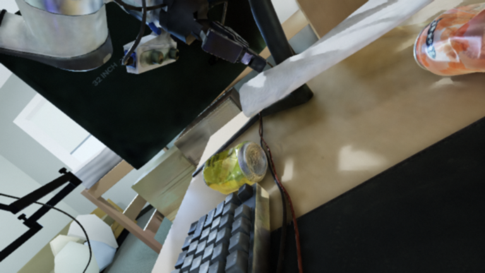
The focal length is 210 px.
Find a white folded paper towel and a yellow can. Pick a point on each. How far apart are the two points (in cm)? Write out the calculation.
White folded paper towel: pixel (382, 18), depth ≈ 25.6 cm
Yellow can: pixel (250, 158), depth ≈ 32.8 cm
Offset across the image ≈ 24.3 cm
Depth offset = 32.8 - 25.6 = 7.2 cm
Total distance = sqrt(offset across the image^2 + depth offset^2) = sqrt(24.3^2 + 7.2^2) = 25.3 cm
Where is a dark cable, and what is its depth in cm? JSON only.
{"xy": [281, 260], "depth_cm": 18.5}
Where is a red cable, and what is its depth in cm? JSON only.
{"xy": [299, 252], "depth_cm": 17.9}
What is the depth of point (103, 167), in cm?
174.2
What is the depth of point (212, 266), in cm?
19.1
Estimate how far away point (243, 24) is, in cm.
63.8
